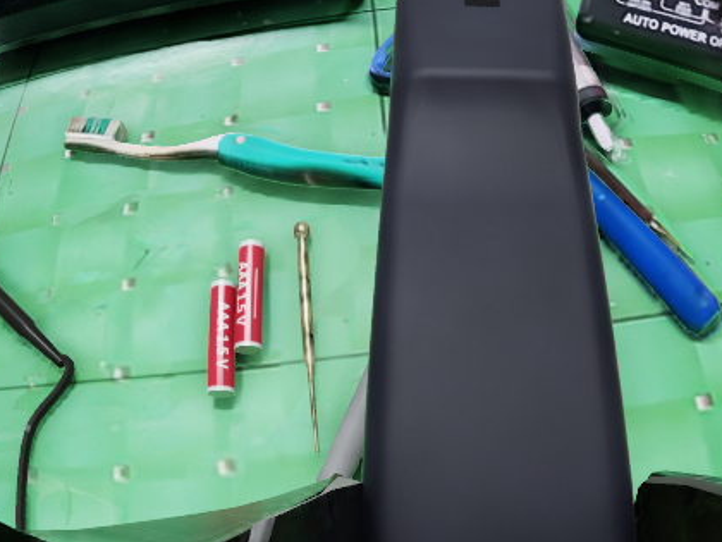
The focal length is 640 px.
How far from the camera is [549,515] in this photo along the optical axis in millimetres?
93

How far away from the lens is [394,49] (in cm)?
14.7

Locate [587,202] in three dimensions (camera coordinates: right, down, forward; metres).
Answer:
(0.047, -0.014, 0.126)

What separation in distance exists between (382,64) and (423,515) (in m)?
0.222

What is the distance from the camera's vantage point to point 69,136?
280 millimetres

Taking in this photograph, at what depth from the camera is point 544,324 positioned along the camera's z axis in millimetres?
111

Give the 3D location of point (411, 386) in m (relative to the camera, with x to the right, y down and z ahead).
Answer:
(0.009, 0.020, 0.108)

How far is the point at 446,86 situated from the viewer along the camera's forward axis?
0.447 feet

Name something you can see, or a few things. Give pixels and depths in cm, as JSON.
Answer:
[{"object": "black multimeter probe", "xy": [24, 327], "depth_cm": 23.8}, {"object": "black remote control", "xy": [501, 288], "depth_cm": 11.6}]

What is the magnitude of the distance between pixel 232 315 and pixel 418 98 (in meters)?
0.123

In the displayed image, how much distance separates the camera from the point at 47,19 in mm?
313

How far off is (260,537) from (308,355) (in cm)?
17.2

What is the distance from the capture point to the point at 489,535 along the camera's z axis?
0.093m

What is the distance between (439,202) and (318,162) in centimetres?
12.4

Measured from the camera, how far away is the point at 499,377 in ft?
0.350
